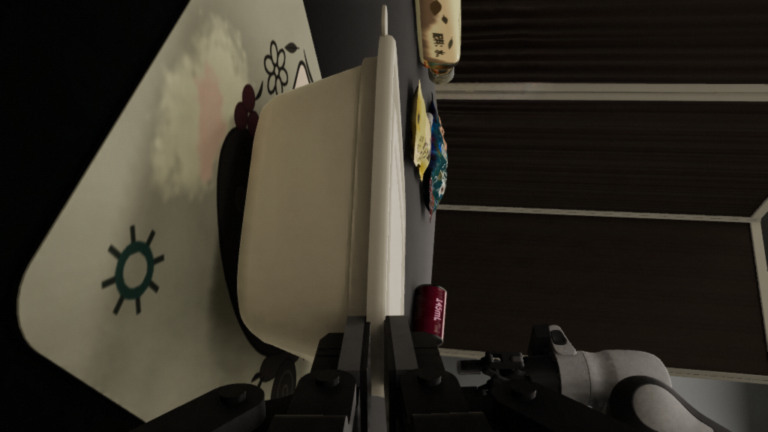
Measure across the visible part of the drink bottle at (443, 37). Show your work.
Actual span ~ 5.9 cm
Opposite edges: (417, 37), (460, 37)
Span in the image = 460 - 417 = 43 px
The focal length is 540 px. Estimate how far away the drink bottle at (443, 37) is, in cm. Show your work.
Distance = focal length * actual span / span in the image = 540 * 5.9 / 43 = 74.1 cm
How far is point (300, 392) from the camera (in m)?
0.107
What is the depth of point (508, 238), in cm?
187.4
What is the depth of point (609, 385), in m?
0.853
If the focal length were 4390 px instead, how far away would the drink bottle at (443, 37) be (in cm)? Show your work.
Distance = focal length * actual span / span in the image = 4390 * 5.9 / 43 = 602.3 cm
